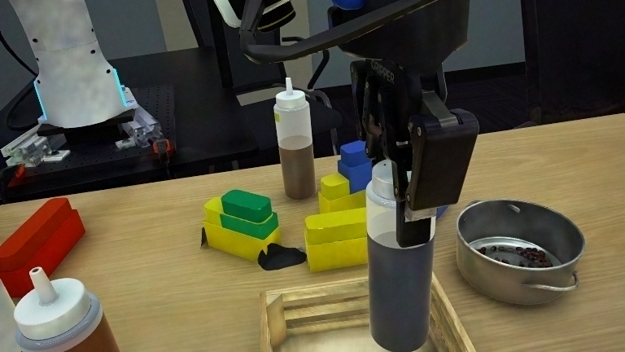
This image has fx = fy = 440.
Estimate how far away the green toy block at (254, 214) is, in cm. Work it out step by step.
Physical size ≈ 6.8 cm
Edges: (222, 205), (278, 222)
Apparent size = √((278 − 222)² + (222 − 205)²) = 59 px
Distance from the camera = focal length × physical size ÷ apparent size = 440 × 6.8 ÷ 59 = 50.7 cm
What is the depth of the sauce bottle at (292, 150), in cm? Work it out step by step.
Physical size ≈ 4.8 cm
Edges: (279, 152), (313, 149)
Apparent size = √((313 − 279)² + (152 − 149)²) = 34 px
Distance from the camera = focal length × physical size ÷ apparent size = 440 × 4.8 ÷ 34 = 62.1 cm
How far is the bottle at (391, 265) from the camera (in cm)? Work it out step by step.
Physical size ≈ 4.7 cm
Edges: (367, 266), (432, 264)
Apparent size = √((432 − 367)² + (266 − 264)²) = 65 px
Distance from the camera = focal length × physical size ÷ apparent size = 440 × 4.7 ÷ 65 = 31.8 cm
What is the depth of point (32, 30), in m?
0.750
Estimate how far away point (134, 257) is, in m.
0.551
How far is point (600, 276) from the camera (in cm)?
45.9
